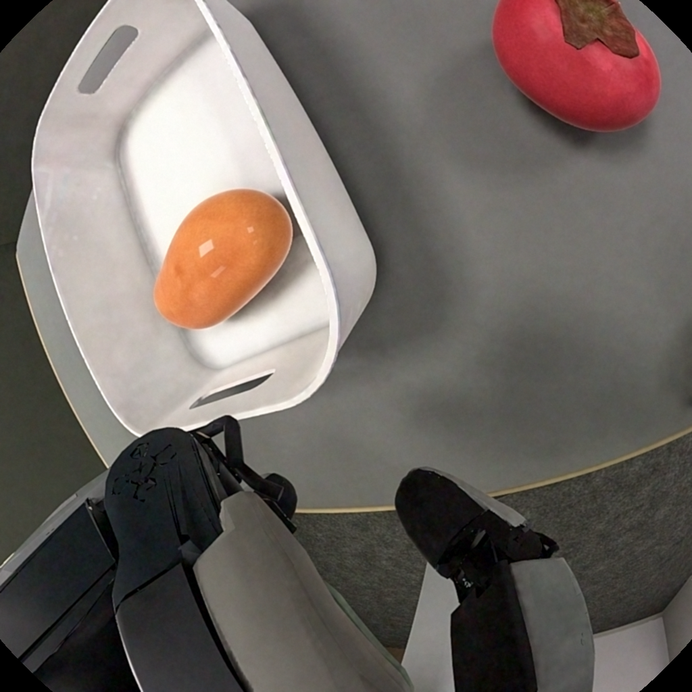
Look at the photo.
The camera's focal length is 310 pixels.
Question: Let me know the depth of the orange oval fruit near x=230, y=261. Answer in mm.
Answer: Approx. 145 millimetres.

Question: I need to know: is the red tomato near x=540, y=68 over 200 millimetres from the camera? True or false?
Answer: False.

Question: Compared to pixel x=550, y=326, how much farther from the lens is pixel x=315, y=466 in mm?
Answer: Approx. 101 millimetres.

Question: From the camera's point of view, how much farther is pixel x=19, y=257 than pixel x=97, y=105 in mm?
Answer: Approx. 238 millimetres.

